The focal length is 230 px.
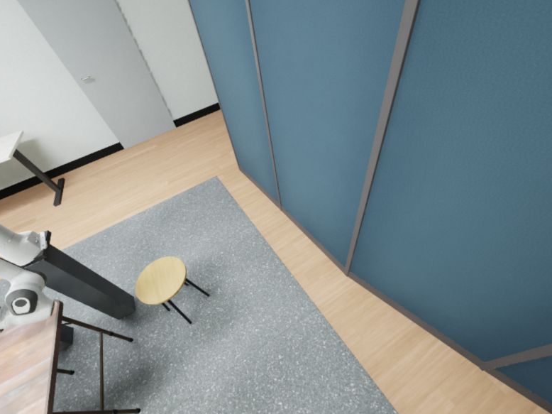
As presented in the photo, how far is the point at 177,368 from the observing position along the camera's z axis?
1.42 metres

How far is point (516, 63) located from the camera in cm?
58.6

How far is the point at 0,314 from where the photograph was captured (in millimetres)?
776

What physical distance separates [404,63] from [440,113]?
0.622 feet

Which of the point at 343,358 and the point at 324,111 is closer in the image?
the point at 324,111

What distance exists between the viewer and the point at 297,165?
1.59 metres

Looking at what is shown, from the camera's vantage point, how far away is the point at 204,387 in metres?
1.33

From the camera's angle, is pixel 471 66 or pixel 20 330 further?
pixel 20 330

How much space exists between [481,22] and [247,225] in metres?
1.92

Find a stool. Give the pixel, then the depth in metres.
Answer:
(162, 277), 1.425 metres

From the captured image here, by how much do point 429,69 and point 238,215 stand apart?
1907 millimetres

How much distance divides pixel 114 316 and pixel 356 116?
6.985 feet

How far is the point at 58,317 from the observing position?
1.04m

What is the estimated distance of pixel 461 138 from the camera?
73.9 centimetres

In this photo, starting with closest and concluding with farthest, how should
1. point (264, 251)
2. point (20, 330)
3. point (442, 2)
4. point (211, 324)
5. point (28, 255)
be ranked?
point (442, 2), point (20, 330), point (28, 255), point (211, 324), point (264, 251)

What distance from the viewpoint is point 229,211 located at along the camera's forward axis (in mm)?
2398

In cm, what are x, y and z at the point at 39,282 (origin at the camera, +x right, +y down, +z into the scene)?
(-98.7, 32.0, 87.3)

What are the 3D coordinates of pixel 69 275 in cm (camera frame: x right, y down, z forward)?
(-124.6, 41.9, 127.1)
